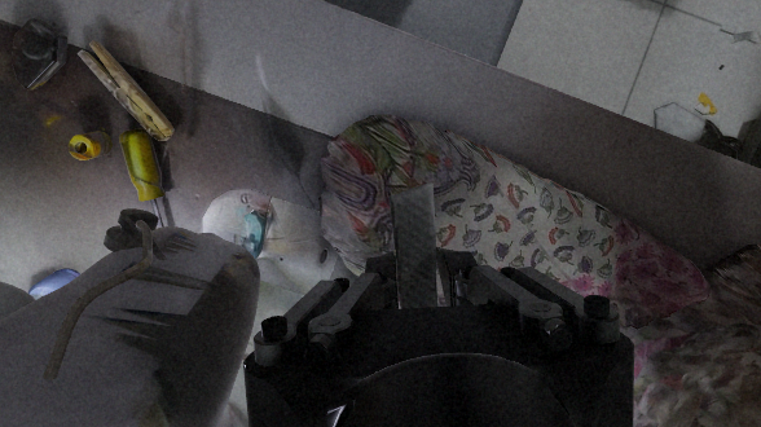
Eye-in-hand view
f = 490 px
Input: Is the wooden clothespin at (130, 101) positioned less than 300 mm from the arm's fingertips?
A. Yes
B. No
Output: A. Yes
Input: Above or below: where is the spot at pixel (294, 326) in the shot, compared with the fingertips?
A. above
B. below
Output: B. below
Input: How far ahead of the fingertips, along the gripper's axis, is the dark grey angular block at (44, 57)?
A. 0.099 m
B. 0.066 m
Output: A. 0.099 m
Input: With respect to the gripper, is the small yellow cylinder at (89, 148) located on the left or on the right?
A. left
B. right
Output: A. left
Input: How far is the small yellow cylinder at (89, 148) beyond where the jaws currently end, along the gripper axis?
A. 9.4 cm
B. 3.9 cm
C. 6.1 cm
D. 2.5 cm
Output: A. 9.4 cm
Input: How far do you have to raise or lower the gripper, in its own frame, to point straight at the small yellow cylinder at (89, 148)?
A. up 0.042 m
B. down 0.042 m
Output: A. up 0.042 m
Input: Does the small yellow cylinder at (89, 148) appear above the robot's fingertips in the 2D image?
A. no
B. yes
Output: B. yes
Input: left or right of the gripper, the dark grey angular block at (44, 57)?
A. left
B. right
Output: A. left
